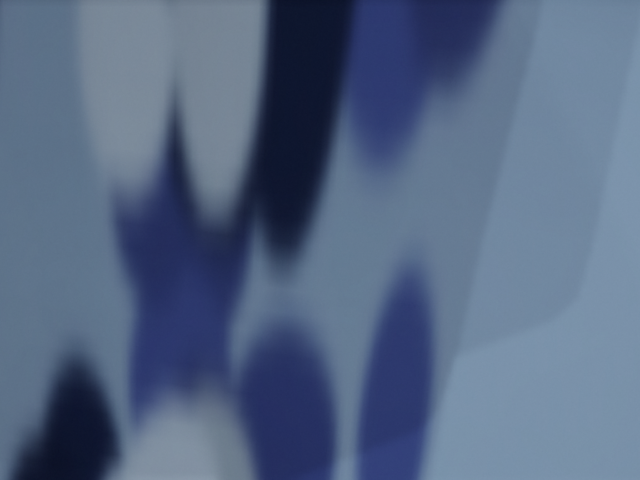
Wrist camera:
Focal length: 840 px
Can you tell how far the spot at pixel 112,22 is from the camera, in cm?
Roughly 3.4 cm.

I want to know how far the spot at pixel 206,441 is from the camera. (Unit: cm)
The depth is 4.0 cm.

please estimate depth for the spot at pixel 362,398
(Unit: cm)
Roughly 3.8 cm.

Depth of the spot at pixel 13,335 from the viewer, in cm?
Roughly 4.0 cm from the viewpoint.

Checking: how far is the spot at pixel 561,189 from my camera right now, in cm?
Around 3.3 cm.

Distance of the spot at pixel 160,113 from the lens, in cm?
Close to 3.5 cm.

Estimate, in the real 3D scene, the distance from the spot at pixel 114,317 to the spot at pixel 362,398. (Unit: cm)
Around 1.2 cm, point to point.

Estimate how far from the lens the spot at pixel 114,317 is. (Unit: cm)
3.9 cm.

